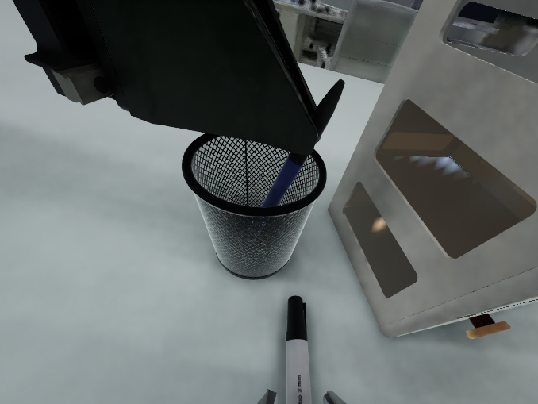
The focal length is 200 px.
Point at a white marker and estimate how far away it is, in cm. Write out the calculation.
Location: (298, 347)
Edge pixels: (286, 398), (310, 398)
Span in pixels = 310 - 286 = 24 px
True span ≈ 1.5 cm
Depth = focal length · true span / span in pixels = 200 · 1.5 / 24 = 12.5 cm
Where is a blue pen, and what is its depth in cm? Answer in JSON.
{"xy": [282, 183], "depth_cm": 12.5}
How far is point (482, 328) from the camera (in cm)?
13.7
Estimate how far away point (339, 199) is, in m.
0.22
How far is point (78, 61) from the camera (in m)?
0.07
